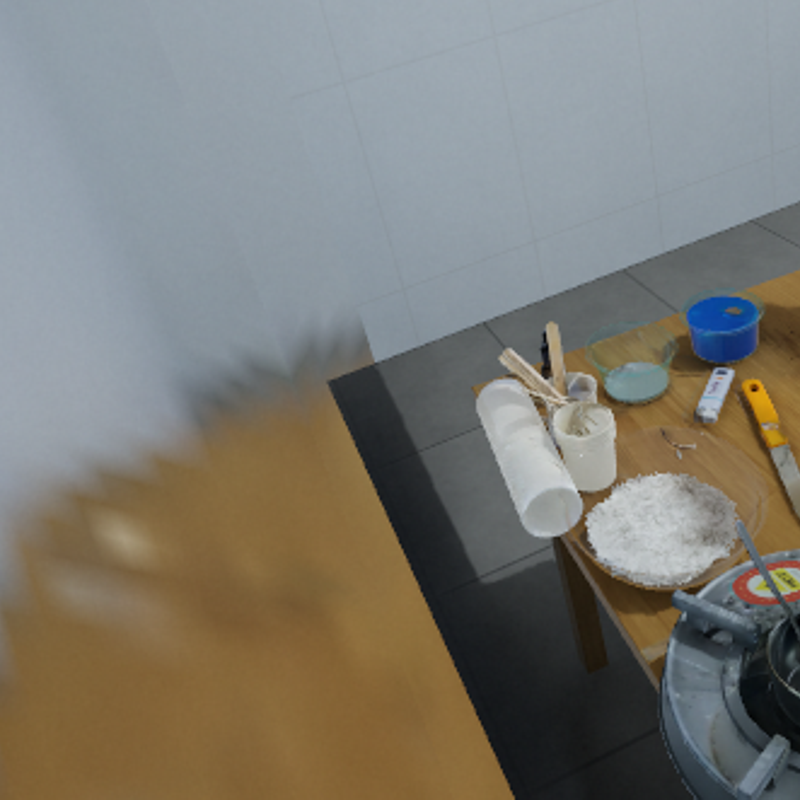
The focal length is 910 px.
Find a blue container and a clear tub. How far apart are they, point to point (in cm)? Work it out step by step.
Blue container: at (735, 337), depth ≈ 110.0 cm
Clear tub: at (622, 354), depth ≈ 114.9 cm
Gap in the image plane ≈ 13.2 cm
Depth gap = 114.9 - 110.0 = 4.9 cm
Distance = sqrt(gap in the image plane^2 + depth gap^2) = sqrt(13.2^2 + 4.9^2) = 14.1 cm
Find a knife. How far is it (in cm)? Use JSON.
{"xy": [796, 494], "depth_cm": 90.8}
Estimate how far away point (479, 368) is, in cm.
212.9
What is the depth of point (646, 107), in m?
2.213
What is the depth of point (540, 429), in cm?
99.9
